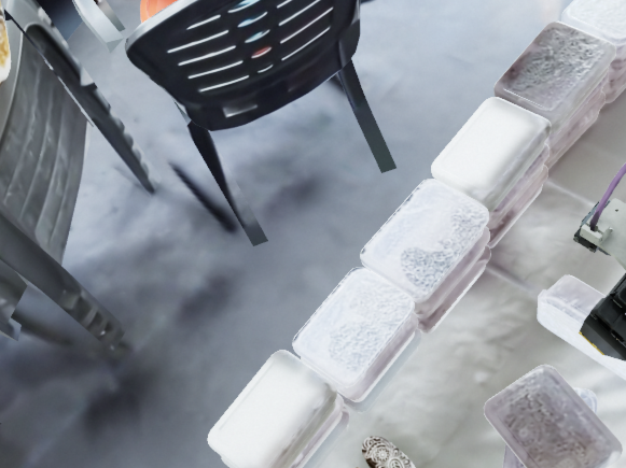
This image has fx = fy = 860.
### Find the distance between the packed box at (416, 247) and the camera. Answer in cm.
101.0 centimetres.

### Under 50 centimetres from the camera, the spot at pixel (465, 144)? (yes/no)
No.

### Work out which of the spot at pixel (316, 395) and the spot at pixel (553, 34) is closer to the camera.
Going with the spot at pixel (316, 395).

